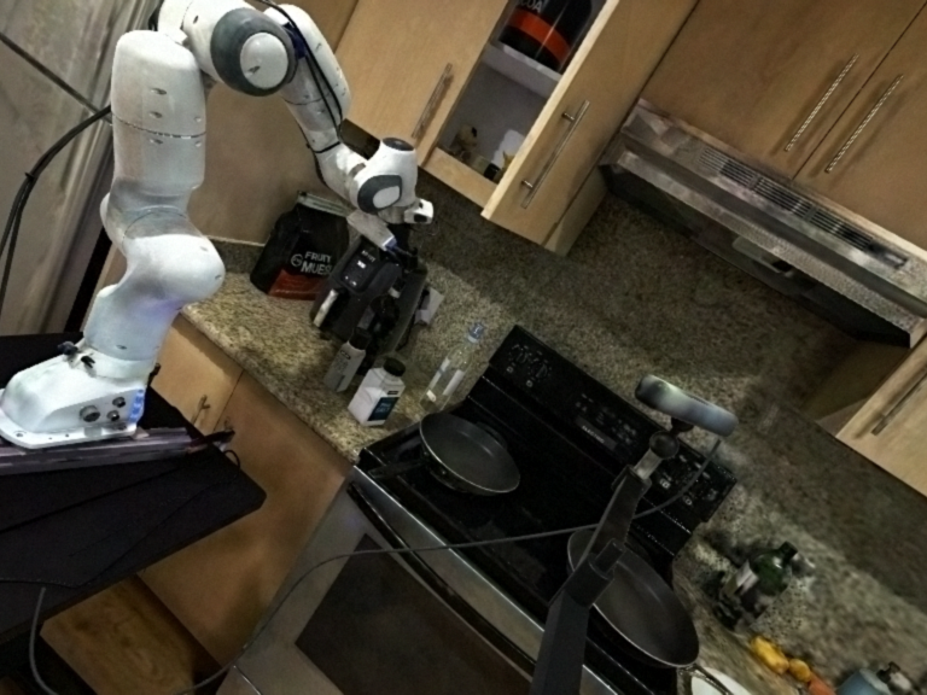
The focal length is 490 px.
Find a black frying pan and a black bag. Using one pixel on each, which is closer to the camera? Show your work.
Black frying pan: at (460, 459), depth ≈ 118.3 cm
Black bag: at (298, 256), depth ≈ 153.2 cm
Depths: 118.3 < 153.2
Closer to the camera: black frying pan
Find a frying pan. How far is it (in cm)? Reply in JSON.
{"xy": [634, 628], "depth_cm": 98.4}
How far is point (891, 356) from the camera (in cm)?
106.4
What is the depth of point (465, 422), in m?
1.29
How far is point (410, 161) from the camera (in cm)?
105.7
